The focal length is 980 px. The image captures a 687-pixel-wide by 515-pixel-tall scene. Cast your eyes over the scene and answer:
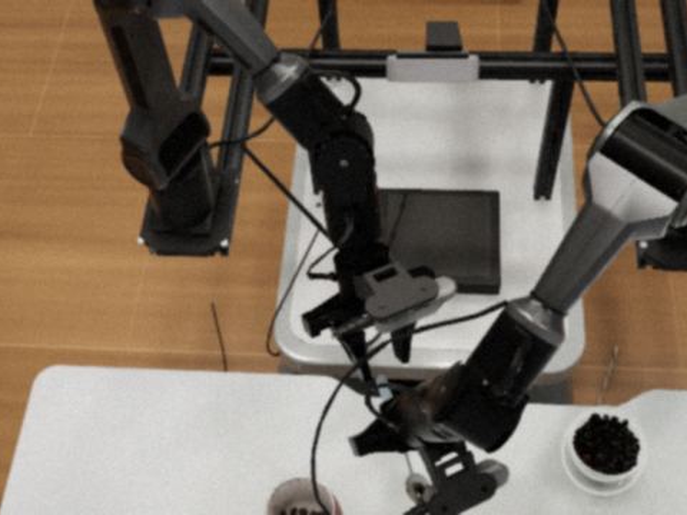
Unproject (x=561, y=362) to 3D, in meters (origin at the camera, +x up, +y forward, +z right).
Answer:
(-0.166, 1.549, 0.345)

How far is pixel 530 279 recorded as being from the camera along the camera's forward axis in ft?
5.354

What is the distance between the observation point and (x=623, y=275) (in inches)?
86.62

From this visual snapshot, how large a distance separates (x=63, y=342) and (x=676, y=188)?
1682 mm

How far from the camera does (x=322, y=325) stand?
978mm

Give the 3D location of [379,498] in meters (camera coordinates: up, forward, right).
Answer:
(-0.293, 1.189, 0.044)

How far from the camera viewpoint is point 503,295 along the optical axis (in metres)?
1.619

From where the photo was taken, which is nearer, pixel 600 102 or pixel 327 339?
pixel 327 339

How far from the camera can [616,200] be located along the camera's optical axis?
31.28 inches

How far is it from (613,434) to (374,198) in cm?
44.3

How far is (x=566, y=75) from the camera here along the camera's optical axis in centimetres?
140.3

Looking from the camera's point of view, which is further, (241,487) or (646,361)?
(646,361)

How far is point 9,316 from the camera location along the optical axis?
2234 millimetres

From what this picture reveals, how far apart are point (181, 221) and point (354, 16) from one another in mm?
1642

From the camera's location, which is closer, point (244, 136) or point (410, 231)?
point (244, 136)

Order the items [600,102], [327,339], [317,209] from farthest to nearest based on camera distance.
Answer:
[600,102]
[317,209]
[327,339]

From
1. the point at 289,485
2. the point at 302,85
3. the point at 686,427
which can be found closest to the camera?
the point at 302,85

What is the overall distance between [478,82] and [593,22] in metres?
0.906

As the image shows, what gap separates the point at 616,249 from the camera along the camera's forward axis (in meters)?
0.796

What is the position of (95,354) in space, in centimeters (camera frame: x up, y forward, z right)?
(-21.4, 217.0, -55.0)

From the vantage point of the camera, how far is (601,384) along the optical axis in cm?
206.2

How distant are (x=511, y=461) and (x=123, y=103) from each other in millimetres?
1699

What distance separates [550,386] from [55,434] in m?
0.935
